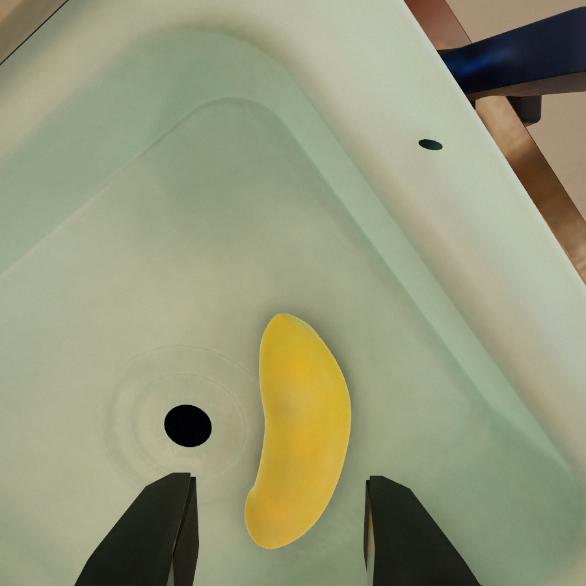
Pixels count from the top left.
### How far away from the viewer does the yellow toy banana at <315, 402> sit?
138 millimetres

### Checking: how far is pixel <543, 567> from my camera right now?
125 millimetres

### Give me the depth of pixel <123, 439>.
175 millimetres

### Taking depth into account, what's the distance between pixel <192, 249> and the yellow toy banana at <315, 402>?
66 millimetres

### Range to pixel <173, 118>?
143 millimetres

